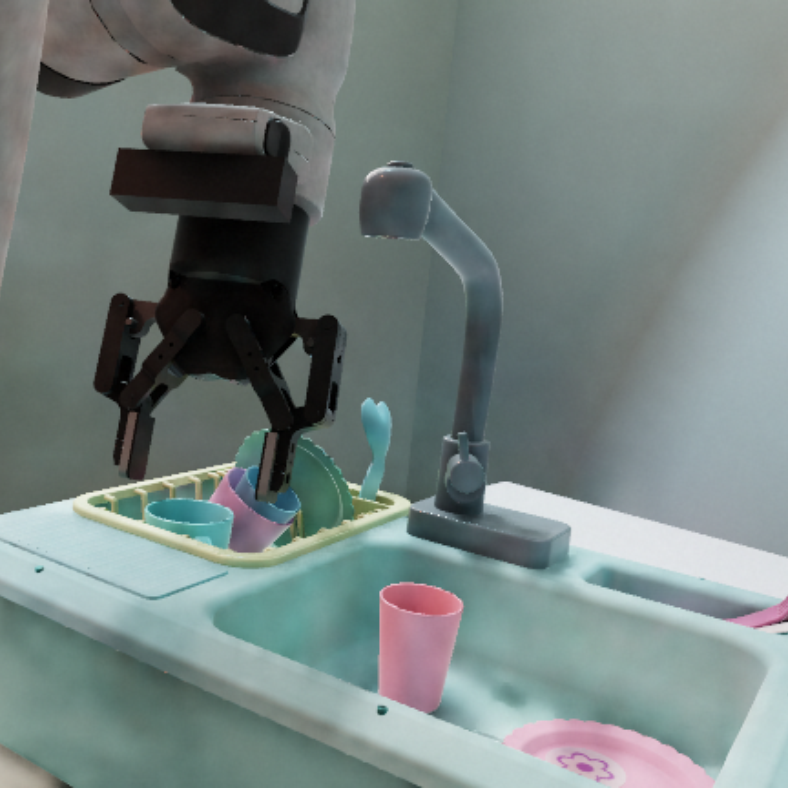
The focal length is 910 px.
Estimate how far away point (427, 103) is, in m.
1.741
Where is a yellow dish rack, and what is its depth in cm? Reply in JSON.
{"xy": [367, 509], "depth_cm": 56.8}
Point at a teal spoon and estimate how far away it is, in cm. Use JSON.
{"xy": [380, 431], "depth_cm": 58.1}
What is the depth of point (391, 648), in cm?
44.1
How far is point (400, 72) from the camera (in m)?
1.676
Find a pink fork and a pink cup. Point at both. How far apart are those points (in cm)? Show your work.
Pink fork: pixel (783, 611), depth ≈ 43.6 cm
Pink cup: pixel (416, 684), depth ≈ 43.8 cm
Difference across the image ≈ 17.9 cm
Depth difference = 43.8 - 43.6 = 0.2 cm
Total distance = √(difference across the image² + depth difference²) = √(17.9² + 0.2²) = 17.9 cm
